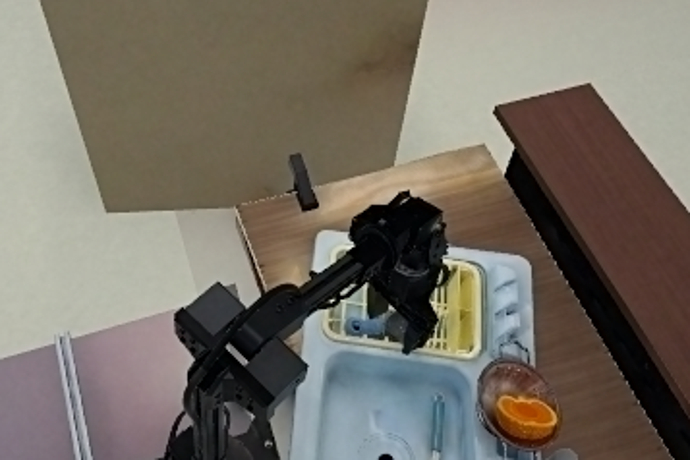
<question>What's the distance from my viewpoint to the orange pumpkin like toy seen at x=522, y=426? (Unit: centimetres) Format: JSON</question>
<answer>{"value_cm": 77.7}</answer>
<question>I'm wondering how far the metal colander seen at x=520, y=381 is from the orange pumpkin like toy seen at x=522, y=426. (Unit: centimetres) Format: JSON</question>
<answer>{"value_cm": 7.0}</answer>
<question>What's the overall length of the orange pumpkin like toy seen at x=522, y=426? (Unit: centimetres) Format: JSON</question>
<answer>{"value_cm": 6.2}</answer>
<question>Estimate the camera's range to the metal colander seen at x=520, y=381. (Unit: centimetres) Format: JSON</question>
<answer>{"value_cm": 83.7}</answer>
